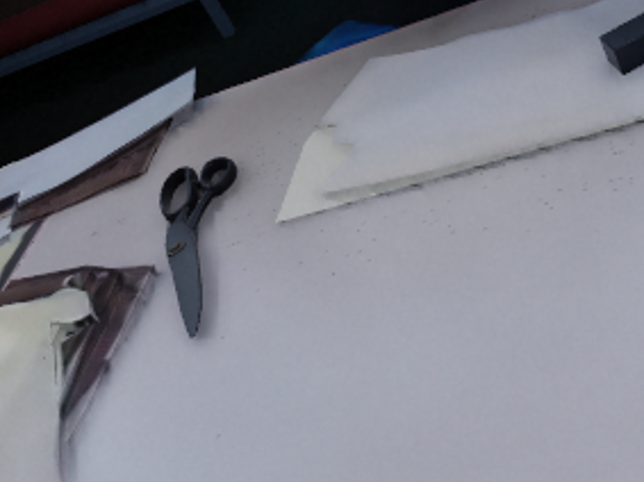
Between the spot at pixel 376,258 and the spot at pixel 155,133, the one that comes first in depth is the spot at pixel 376,258.
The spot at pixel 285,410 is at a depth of 0.73 m.
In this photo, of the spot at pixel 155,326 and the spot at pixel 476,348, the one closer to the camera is the spot at pixel 476,348.
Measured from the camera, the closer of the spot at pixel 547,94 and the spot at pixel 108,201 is the spot at pixel 547,94.
